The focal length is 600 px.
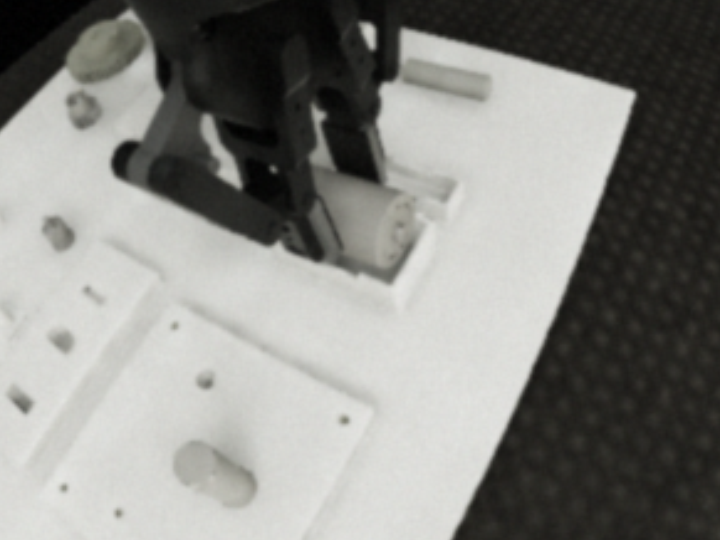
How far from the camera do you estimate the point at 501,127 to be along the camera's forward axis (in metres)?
0.310

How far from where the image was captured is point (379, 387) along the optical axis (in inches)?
9.74

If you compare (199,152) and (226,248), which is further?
(226,248)

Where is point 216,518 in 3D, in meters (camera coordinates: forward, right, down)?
(0.219, -0.056, 0.097)

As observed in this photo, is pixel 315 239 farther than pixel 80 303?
No

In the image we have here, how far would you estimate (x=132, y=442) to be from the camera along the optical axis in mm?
240

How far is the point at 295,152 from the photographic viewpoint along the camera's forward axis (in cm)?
18.4

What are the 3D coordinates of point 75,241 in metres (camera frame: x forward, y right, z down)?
(0.312, -0.159, -0.012)

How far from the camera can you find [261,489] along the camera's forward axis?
22.3cm

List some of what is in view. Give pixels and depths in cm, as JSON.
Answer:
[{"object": "thin gray rod", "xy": [461, 80], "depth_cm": 31.4}, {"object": "thick gray cylinder", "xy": [362, 224], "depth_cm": 23.4}, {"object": "large gray gear", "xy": [107, 50], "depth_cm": 38.2}, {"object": "gray cylinder peg", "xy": [199, 474], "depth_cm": 18.8}]

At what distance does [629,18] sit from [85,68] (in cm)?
38.2

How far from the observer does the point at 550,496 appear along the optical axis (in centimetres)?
21.9

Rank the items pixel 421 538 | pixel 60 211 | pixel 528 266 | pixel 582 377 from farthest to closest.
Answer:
pixel 60 211 → pixel 528 266 → pixel 582 377 → pixel 421 538

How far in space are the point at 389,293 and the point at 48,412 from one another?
0.167 m

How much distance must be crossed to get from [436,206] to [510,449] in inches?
4.51

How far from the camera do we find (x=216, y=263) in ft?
0.955

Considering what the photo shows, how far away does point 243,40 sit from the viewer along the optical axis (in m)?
0.155

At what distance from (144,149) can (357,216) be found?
0.099 m
